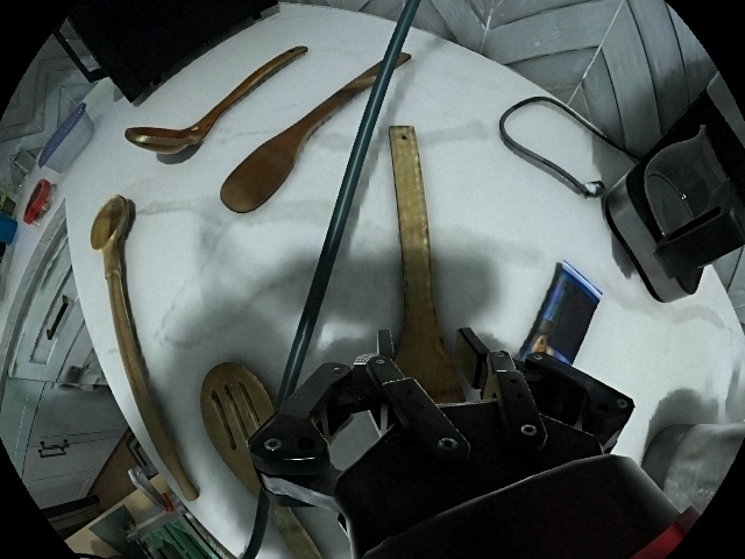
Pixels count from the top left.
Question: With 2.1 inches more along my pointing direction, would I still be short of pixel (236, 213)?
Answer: Yes.

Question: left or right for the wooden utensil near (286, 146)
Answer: Left.

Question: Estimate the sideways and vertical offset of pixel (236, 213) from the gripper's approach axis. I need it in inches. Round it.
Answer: Left: 6 inches; up: 3 inches.

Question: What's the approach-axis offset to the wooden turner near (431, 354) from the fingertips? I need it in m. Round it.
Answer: Roughly 0.01 meters.

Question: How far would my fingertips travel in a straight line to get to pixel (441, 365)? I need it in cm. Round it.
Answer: Roughly 3 centimeters.

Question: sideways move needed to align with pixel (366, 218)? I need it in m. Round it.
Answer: Left: 0.04 meters.

